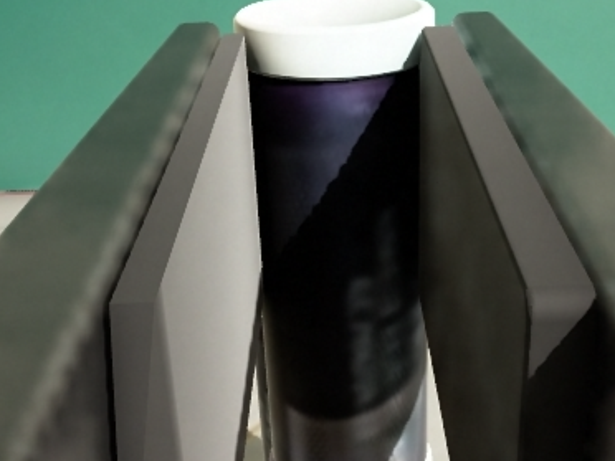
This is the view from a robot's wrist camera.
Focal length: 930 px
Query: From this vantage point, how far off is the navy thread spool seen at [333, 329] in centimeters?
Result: 9.3 cm
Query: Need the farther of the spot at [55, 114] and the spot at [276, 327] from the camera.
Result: the spot at [55, 114]
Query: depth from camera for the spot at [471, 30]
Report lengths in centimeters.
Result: 7.9 cm
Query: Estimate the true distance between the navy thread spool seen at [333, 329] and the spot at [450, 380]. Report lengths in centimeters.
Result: 2.5 cm
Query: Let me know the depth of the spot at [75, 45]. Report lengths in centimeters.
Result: 39.6 cm
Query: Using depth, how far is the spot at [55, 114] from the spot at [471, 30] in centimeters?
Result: 34.8 cm
